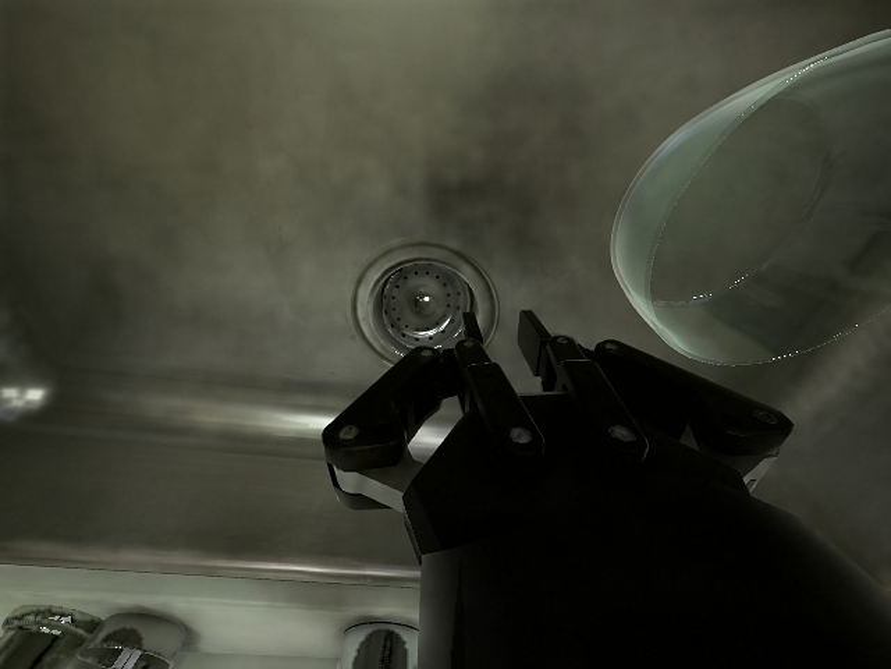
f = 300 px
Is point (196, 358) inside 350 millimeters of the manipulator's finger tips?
yep
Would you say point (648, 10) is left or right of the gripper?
Right for point (648, 10).
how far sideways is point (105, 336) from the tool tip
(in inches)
Something like 12.3 inches to the left.
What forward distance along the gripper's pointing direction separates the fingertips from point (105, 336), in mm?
Approximately 69 millimeters.
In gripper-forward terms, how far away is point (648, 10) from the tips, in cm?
5.0 centimeters or so.
